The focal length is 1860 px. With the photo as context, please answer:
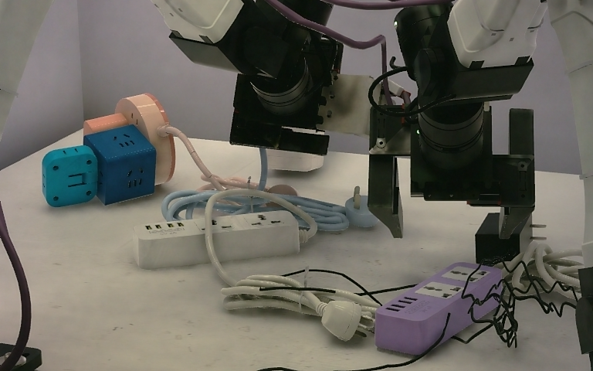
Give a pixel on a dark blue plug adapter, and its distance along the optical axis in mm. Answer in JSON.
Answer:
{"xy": [131, 173], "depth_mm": 1991}

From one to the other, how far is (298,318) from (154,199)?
0.400m

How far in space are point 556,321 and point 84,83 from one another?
88.9cm

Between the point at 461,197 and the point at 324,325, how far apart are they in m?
0.183

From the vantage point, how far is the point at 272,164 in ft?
6.827

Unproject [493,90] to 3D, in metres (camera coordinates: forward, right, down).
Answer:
(1.543, 0.163, -0.078)

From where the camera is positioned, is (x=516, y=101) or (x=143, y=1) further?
(x=143, y=1)

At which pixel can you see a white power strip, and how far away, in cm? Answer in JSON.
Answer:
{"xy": [251, 235], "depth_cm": 181.5}

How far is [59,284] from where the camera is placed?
1766 mm

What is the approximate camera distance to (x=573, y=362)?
1551 mm

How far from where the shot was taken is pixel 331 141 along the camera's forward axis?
222.6 centimetres

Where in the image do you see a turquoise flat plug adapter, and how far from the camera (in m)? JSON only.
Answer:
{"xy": [67, 180], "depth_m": 1.980}

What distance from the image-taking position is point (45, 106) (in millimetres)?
2267

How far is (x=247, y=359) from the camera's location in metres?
1.574

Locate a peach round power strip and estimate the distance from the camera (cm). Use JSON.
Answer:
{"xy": [141, 110], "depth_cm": 201.5}

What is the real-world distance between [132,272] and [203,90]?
523 mm

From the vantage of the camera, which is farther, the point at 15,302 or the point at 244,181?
the point at 244,181

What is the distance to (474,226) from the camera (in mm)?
1903

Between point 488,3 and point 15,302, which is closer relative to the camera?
point 488,3

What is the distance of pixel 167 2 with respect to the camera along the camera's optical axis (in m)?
1.650

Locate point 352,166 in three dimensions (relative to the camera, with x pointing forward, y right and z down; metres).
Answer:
(2.123, 0.064, -0.022)
